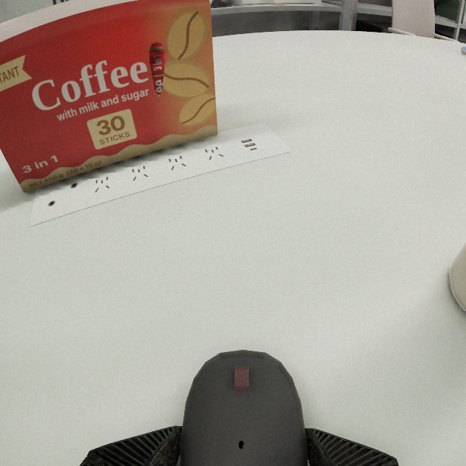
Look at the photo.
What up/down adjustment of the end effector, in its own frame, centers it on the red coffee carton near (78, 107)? 22.4 cm up
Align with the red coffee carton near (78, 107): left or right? left
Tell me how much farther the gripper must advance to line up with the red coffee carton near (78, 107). approximately 10.7 cm
